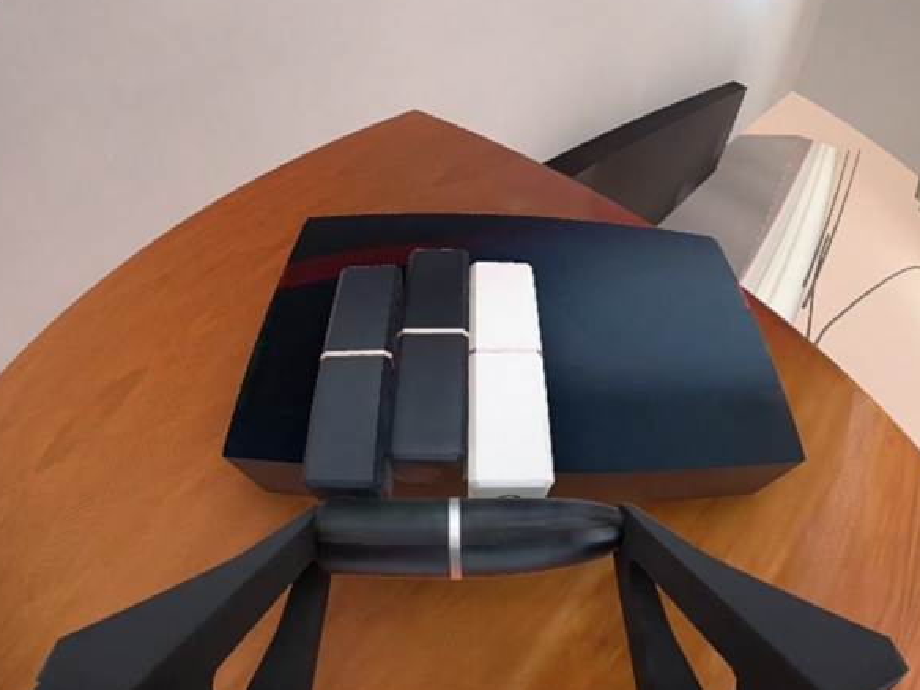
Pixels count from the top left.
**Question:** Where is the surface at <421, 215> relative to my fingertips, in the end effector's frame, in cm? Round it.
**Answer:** In the end effector's frame, the offset from the fingertips to the surface at <421, 215> is 2 cm to the left, 7 cm up and 12 cm forward.

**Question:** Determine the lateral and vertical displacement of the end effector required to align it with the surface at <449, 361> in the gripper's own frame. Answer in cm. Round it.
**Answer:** To center the surface at <449, 361> on the tool axis, the gripper moves 1 cm to the left and 3 cm up.

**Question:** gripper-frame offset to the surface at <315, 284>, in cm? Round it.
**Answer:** The TCP reaches the surface at <315, 284> after a tool-frame translation of 6 cm to the left, 5 cm up and 8 cm forward.

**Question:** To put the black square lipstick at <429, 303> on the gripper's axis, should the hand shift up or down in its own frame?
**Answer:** For pointing at the black square lipstick at <429, 303>, the required vertical shift in gripper coordinates is up.

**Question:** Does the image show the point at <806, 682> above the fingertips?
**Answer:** No.

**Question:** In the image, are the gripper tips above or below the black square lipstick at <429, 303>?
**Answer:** In the image, the gripper tips are below the black square lipstick at <429, 303>.

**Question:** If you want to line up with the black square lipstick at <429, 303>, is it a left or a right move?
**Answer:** I'm going with left.

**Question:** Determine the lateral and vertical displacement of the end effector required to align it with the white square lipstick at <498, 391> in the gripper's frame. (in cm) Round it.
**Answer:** 1 cm to the right and 3 cm up should do it.

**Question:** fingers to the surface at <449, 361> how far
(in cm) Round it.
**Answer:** Close to 4 cm.

